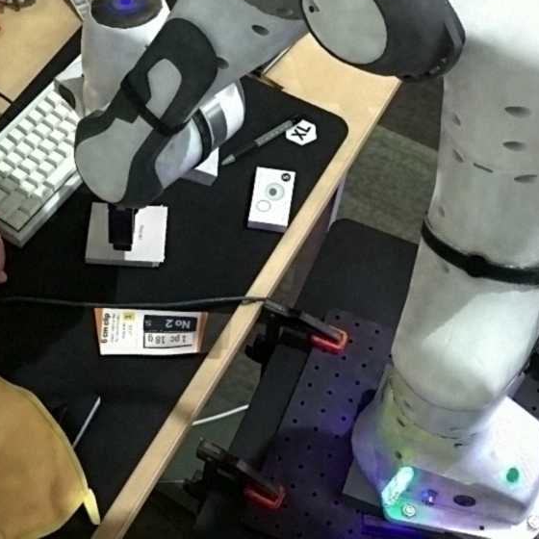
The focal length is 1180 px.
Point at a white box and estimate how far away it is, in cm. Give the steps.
Location: (276, 186)
Edges: (252, 196), (290, 202)
Apparent span = sqrt((290 - 252)**2 + (202 - 196)**2) = 38 px
Physical span ~ 4.9 cm
Depth = focal length * physical span / apparent span = 1180 * 4.9 / 38 = 152.2 cm
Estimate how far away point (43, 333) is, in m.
1.363
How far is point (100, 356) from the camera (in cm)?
135.2
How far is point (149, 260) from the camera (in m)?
1.415
